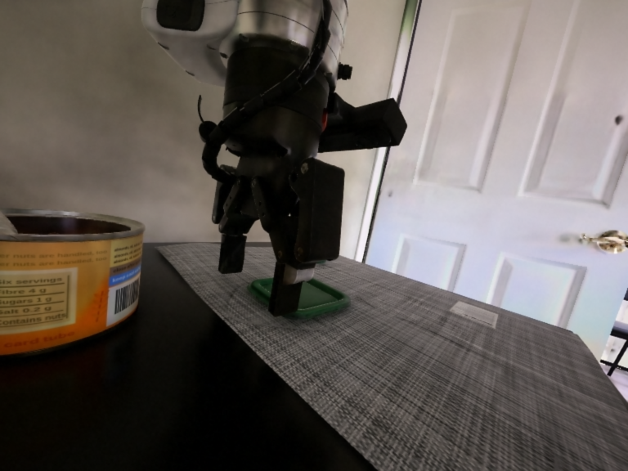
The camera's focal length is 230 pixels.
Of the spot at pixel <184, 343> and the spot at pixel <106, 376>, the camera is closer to the spot at pixel <106, 376>.
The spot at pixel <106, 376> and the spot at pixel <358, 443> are 121 mm apart.
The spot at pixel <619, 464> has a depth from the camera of 107 mm.
